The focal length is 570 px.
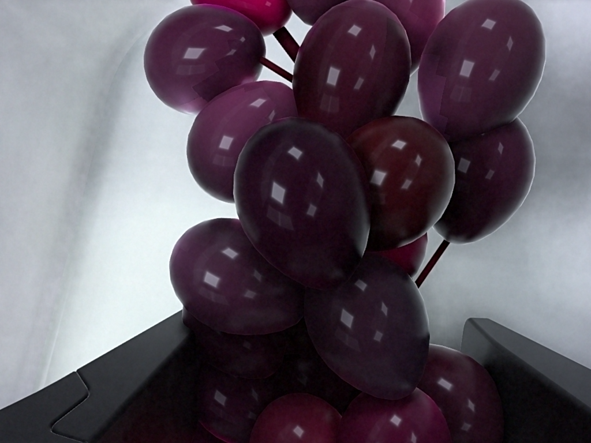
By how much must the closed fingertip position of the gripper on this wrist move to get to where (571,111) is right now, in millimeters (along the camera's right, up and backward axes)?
(59, 49, -23)

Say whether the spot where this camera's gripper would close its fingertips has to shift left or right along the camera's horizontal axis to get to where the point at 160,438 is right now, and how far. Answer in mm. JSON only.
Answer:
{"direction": "left", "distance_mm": 25}

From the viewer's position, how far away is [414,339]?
7.6 cm

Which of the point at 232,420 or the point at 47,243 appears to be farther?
the point at 47,243

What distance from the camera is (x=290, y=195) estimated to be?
0.063 meters

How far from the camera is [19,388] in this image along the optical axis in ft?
0.574

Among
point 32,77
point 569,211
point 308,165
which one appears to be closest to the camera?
point 308,165

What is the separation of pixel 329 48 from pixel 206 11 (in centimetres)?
2.2

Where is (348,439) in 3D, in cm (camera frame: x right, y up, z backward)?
(0.8, -3.2, -8.2)

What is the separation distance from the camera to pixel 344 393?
3.72 inches

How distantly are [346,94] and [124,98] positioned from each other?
0.132 m

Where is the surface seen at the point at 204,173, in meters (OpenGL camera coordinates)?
(-0.014, 0.007, -0.088)

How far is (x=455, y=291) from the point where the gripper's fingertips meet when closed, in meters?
0.040

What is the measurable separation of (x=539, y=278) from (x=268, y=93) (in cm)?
7.9

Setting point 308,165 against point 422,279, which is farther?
point 422,279

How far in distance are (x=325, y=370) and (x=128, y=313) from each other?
0.095 metres

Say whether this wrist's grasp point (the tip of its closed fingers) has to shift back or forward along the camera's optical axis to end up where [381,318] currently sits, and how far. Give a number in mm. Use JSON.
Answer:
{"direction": "back", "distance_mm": 36}

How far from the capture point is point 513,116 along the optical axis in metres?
0.084

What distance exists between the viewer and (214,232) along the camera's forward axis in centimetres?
8.1

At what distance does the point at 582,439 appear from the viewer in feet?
0.231

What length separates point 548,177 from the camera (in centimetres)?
13.1

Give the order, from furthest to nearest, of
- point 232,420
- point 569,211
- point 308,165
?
point 569,211 > point 232,420 > point 308,165

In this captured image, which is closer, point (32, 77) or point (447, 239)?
point (447, 239)

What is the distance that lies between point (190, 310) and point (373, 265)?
27 mm

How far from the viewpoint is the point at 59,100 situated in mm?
180

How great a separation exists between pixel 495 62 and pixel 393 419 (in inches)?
2.04

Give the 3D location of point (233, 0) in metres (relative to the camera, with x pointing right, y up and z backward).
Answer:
(-0.010, 0.037, -0.094)
